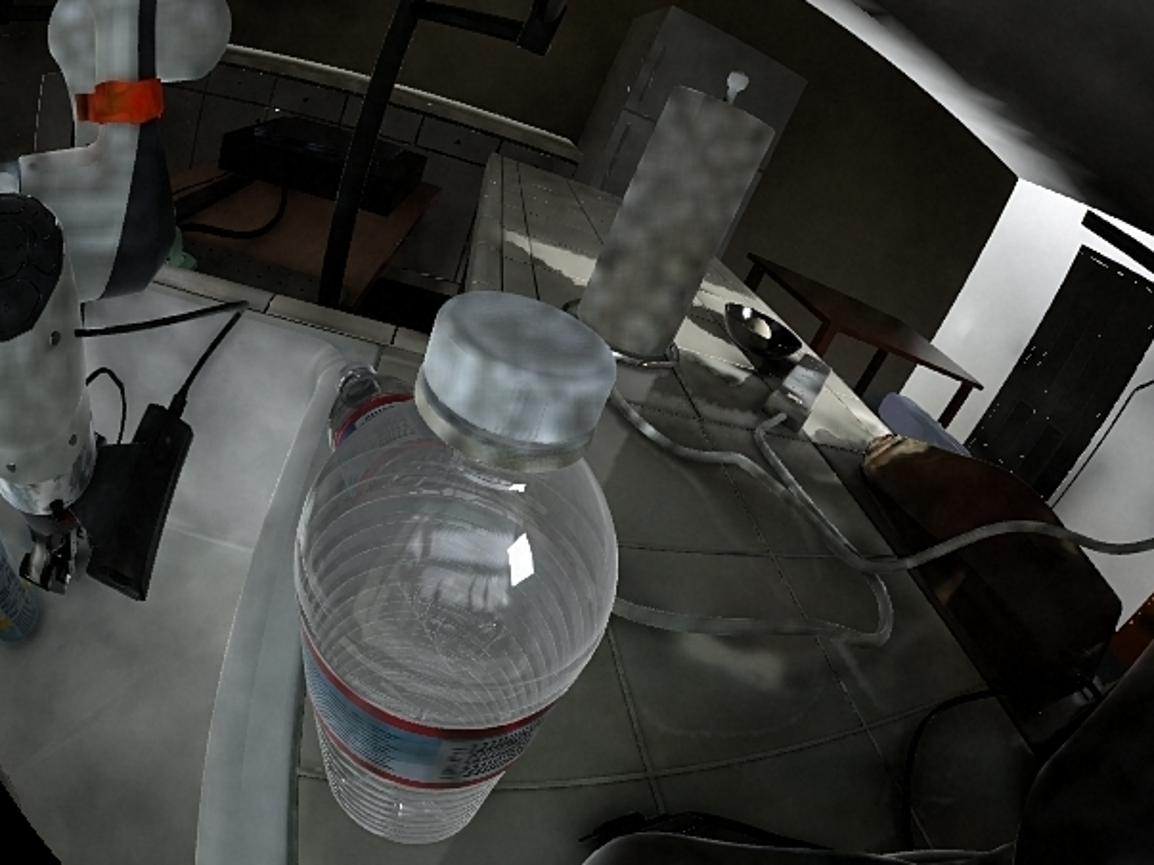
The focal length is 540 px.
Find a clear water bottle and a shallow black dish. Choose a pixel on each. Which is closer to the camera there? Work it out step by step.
Clear water bottle: pixel (410, 601), depth: about 6.4 cm
Shallow black dish: pixel (764, 347), depth: about 76.4 cm
Comparison: 6.4 < 76.4
Closer: clear water bottle
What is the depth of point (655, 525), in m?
0.36
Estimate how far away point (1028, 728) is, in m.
0.28
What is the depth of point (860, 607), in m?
0.36
